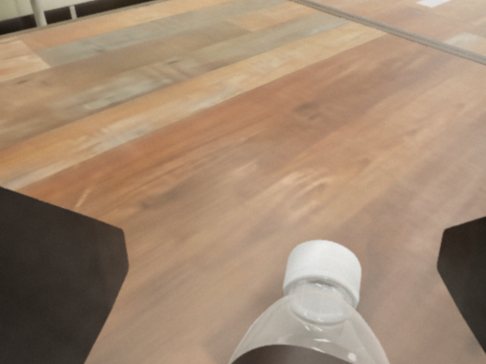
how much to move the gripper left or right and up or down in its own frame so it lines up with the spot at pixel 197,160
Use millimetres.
left by 52, then down by 68
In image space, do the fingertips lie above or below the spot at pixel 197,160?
below
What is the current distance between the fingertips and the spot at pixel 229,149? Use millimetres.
211
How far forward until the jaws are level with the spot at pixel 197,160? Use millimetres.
185
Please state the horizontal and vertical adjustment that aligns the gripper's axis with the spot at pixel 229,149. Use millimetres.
left by 30, then down by 66
